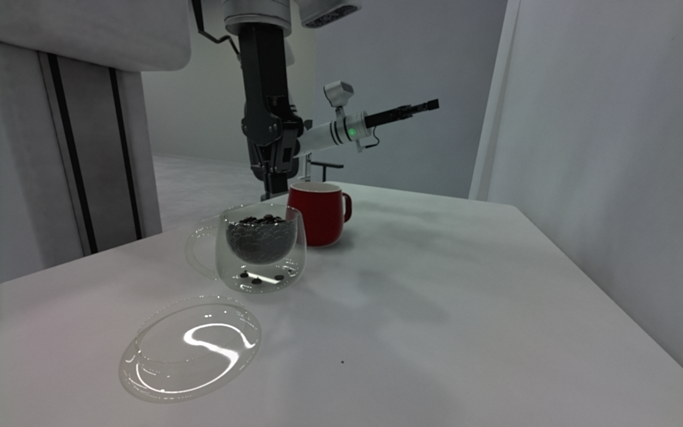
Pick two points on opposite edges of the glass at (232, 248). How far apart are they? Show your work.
Physical span ~ 12.1 cm
Edges: (184, 248), (306, 248)
Span in pixels = 306 - 184 = 122 px
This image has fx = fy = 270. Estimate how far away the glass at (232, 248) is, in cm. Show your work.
Distance from the camera = focal length * physical span / span in pixels = 270 * 12.1 / 122 = 26.8 cm
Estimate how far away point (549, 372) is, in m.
0.21
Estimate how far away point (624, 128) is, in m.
0.38
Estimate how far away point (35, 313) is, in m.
0.23
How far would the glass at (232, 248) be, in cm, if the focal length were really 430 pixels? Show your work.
Distance from the camera = focal length * physical span / span in pixels = 430 * 12.1 / 122 = 42.6 cm
